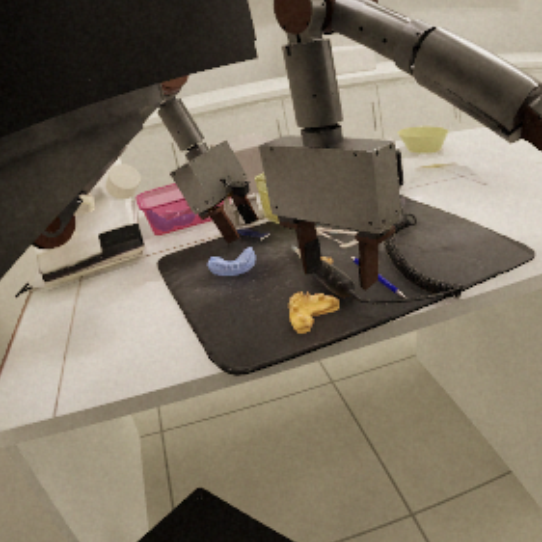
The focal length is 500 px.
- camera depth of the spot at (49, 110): 173 mm
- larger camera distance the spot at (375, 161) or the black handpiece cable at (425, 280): the black handpiece cable at (425, 280)
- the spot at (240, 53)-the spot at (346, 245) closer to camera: the spot at (240, 53)
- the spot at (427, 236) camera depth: 792 mm
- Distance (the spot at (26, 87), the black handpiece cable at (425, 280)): 560 mm
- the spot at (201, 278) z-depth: 775 mm
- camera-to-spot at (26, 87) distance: 163 mm
